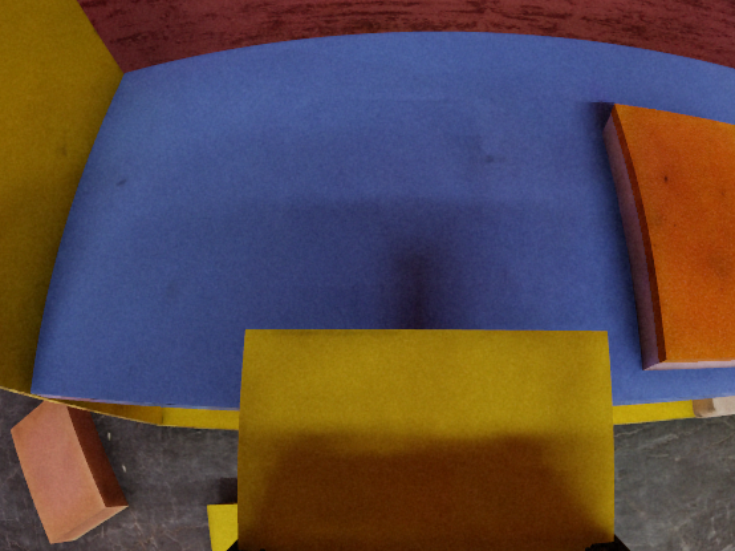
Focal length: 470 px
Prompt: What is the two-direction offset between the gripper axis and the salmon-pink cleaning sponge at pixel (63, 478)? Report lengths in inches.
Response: The sideways and vertical offset from the gripper's axis to the salmon-pink cleaning sponge at pixel (63, 478) is 10.4 inches to the left and 5.5 inches down.

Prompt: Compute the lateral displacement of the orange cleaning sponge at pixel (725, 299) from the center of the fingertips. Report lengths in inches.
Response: 4.5 inches to the right to line up with the orange cleaning sponge at pixel (725, 299).

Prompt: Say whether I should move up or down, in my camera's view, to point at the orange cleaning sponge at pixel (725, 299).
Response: Up, toward the orange cleaning sponge at pixel (725, 299).

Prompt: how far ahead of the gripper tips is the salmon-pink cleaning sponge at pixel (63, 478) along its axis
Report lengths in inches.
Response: Around 4.3 inches forward.

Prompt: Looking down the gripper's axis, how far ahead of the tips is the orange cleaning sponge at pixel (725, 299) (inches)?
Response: 3.0 inches in the pointing direction.

